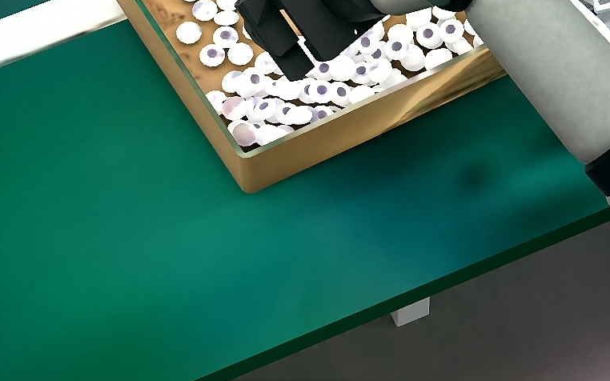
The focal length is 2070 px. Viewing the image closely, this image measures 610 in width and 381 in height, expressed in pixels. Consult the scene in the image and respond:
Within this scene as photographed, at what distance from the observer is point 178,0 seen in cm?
159.0

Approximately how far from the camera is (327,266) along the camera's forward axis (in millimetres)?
1491

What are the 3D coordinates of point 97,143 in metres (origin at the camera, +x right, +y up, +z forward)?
(-0.155, 0.035, 1.546)

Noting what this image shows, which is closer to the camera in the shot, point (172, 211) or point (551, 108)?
point (551, 108)

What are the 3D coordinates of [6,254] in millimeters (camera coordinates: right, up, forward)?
(-217, -47, 1504)

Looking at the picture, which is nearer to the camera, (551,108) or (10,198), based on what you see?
(551,108)

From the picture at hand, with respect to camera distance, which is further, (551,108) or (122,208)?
(122,208)

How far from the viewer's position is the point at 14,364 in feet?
4.801

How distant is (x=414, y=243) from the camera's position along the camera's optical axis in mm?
1497

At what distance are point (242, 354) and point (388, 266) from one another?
12.5 centimetres

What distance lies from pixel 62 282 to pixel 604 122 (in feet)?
1.527

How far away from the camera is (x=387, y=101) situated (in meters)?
1.502

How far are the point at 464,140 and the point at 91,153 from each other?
278mm

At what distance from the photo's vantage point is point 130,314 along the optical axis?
1478mm

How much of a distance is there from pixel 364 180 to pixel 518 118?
0.412 ft

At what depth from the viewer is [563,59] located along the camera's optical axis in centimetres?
120.6

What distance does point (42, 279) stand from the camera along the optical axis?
1.494 m
